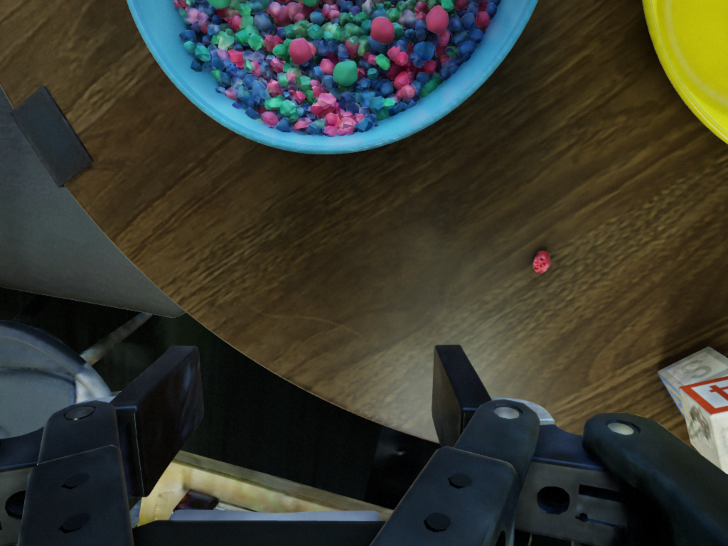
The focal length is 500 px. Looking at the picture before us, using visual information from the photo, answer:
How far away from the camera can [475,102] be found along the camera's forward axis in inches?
10.02

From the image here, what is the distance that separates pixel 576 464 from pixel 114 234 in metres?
0.286

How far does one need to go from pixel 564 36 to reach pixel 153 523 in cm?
26.3

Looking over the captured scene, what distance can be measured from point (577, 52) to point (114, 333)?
1278mm

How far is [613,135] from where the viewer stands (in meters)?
0.248

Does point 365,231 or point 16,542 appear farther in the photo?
point 365,231

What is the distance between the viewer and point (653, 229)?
9.96 inches

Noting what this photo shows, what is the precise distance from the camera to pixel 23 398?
1023 millimetres

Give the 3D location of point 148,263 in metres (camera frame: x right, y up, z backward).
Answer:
(-0.128, 0.006, -0.296)

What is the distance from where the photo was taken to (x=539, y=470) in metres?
0.088

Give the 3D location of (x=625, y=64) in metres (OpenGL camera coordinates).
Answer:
(0.127, 0.101, -0.242)

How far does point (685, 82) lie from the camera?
0.761 feet

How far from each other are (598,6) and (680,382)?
18.7 centimetres

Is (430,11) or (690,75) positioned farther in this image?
(690,75)

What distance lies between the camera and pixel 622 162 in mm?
249

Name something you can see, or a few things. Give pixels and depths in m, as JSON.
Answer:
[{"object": "blue bowl", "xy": [163, 30], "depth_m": 0.214}]

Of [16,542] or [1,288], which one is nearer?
[16,542]

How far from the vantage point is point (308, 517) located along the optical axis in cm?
6.9
